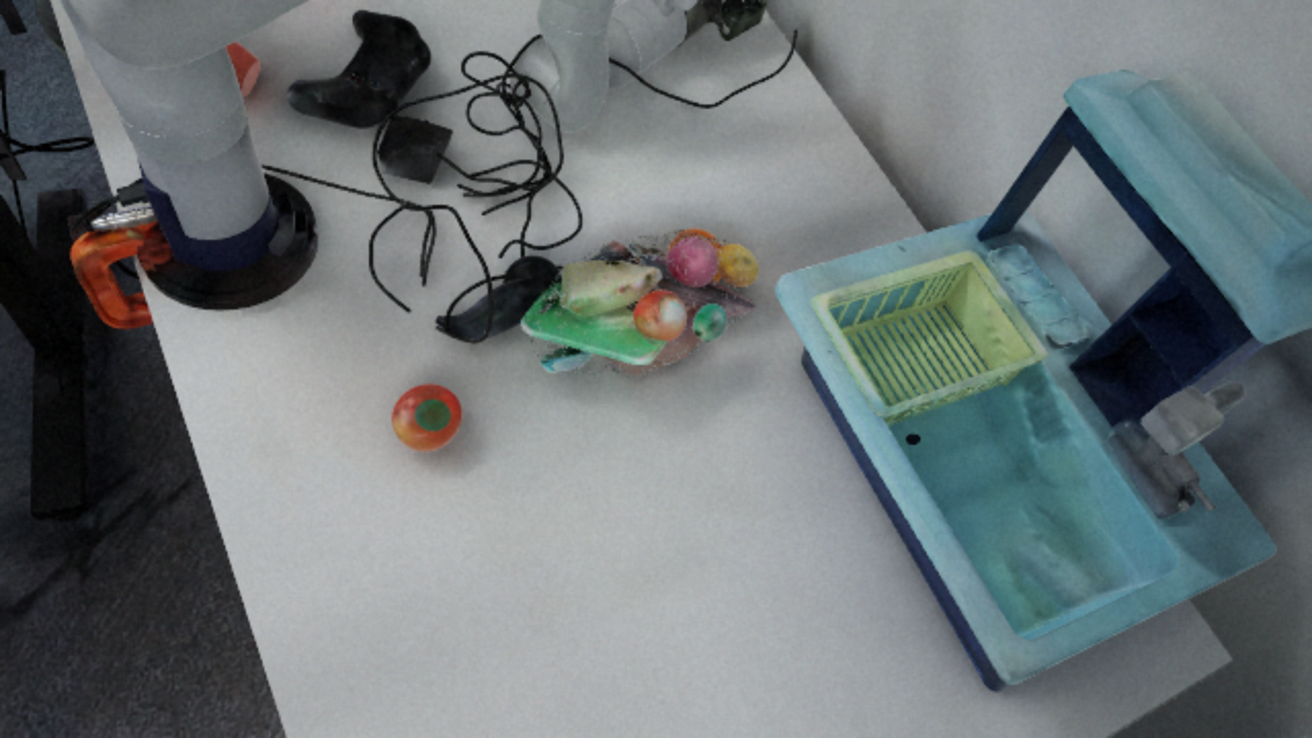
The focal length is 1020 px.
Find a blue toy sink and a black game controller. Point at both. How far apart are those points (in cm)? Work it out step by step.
Blue toy sink: at (1085, 548), depth ≈ 93.1 cm
Black game controller: at (374, 76), depth ≈ 104.2 cm
Difference across the image ≈ 82.6 cm
Depth difference = 104.2 − 93.1 = 11.1 cm
Straight-line distance = √(difference across the image² + depth difference²) = √(82.6² + 11.1²) = 83.3 cm
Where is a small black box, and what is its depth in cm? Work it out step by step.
Position in the image: (400, 148)
Opposite edges: (403, 177), (422, 121)
Apparent span = √((422 − 403)² + (177 − 121)²) = 59 px
Real span ≈ 6.1 cm
Distance from the camera = focal length × real span ÷ apparent span = 1020 × 6.1 ÷ 59 = 105.5 cm
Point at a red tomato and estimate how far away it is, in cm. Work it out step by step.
Position in the image: (419, 427)
Opposite edges: (402, 442), (452, 391)
Apparent span = √((452 − 402)² + (442 − 391)²) = 71 px
Real span ≈ 6.1 cm
Distance from the camera = focal length × real span ÷ apparent span = 1020 × 6.1 ÷ 71 = 87.6 cm
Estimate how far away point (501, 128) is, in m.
1.090
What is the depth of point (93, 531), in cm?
153.6
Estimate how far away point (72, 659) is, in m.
1.444
